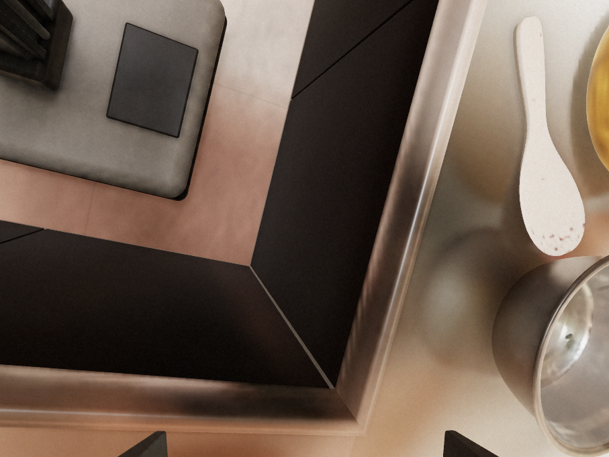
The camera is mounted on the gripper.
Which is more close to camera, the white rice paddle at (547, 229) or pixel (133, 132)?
white rice paddle at (547, 229)
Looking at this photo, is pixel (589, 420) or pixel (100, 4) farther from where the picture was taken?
pixel (100, 4)
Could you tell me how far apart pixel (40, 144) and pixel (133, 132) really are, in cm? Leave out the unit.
17.9
